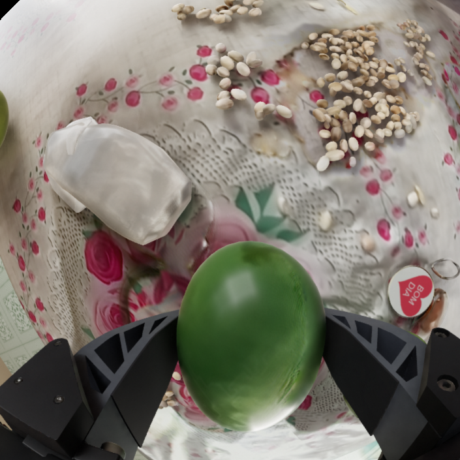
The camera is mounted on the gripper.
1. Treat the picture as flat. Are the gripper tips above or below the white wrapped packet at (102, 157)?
below
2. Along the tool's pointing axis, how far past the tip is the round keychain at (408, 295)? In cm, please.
2.0 cm
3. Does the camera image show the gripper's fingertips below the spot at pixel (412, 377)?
no
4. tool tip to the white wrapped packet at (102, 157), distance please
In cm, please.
11.9 cm
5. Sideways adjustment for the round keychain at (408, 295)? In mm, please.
right by 115 mm
